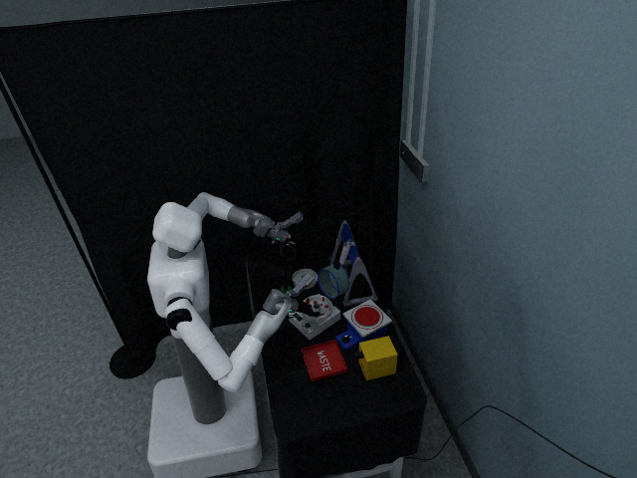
Quick check: how far is the yellow box seen at <373, 352> from the waste tray seen at <323, 366> (centimeters)? Format: JSON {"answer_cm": 23}
I'd like the distance from the camera to the hot plate seen at <346, 337>. Answer in centimeters. Format: JSON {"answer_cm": 197}
Say the depth of the yellow box seen at <373, 352>. Answer in centimeters. Format: JSON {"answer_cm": 180}
So how far away from us is the lab equipment seen at <336, 276> in this picture (centimeters)? Format: JSON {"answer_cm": 199}
